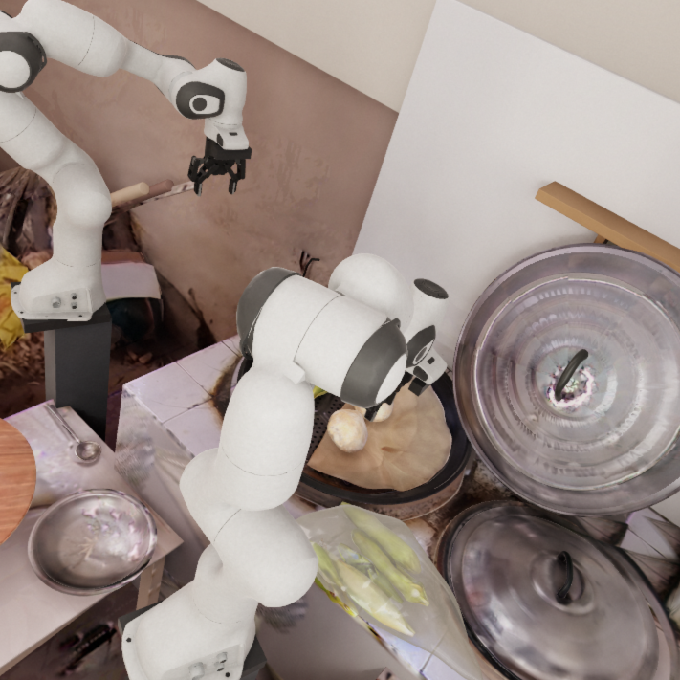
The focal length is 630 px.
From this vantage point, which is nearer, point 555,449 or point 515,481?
point 555,449

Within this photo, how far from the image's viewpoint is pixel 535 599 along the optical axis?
1274 mm

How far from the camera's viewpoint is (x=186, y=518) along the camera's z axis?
154.5 centimetres

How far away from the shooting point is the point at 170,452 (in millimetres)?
1479

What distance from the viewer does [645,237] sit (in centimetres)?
137.9

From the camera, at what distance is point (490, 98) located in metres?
1.522

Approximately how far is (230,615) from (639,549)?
3.484 ft

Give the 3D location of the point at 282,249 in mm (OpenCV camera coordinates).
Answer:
(-202, -320, 2223)

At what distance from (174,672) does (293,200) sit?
58.23 inches

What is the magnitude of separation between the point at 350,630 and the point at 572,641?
1.417 feet

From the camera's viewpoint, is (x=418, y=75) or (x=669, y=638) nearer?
(x=669, y=638)

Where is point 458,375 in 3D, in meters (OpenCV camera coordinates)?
(0.303, 0.090, 1.608)

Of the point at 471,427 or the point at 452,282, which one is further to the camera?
the point at 452,282

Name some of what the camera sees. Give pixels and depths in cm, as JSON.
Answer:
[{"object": "dough ball", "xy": [348, 437], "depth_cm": 150.2}, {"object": "metal spoon", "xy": [88, 449], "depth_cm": 170.8}, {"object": "large metal lid", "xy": [551, 362], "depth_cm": 139.8}, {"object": "steel basin", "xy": [104, 559], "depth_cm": 150.0}, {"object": "domed metal lid", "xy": [549, 589], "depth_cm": 129.3}]

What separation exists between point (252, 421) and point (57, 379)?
1.220 metres

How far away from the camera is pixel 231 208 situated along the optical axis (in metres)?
2.323

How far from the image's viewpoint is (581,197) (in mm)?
1462

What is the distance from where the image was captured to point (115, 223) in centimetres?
277.4
